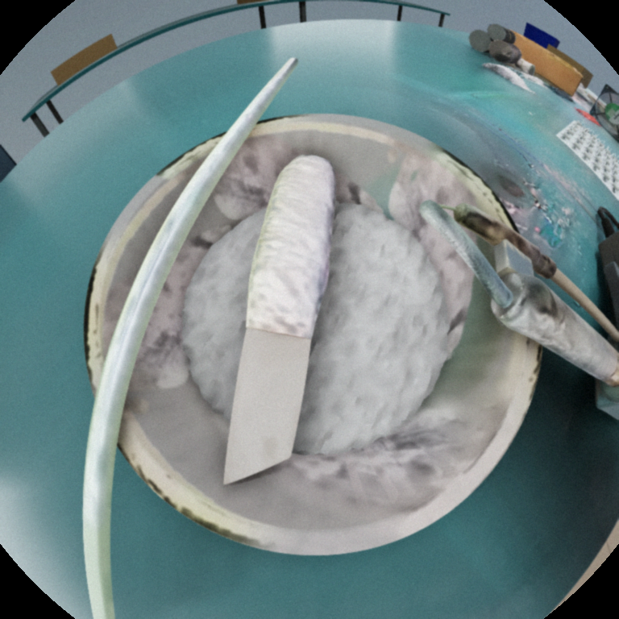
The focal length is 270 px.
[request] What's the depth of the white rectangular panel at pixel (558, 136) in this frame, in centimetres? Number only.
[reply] 16.9
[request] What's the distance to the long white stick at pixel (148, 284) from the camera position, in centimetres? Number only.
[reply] 5.3
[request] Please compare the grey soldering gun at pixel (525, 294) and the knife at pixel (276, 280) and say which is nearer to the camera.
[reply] grey soldering gun
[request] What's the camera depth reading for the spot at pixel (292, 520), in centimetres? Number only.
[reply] 4.5
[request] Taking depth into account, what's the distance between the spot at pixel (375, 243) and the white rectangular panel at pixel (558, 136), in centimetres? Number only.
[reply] 33.3
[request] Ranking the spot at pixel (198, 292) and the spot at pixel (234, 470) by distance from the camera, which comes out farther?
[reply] spot at pixel (198, 292)
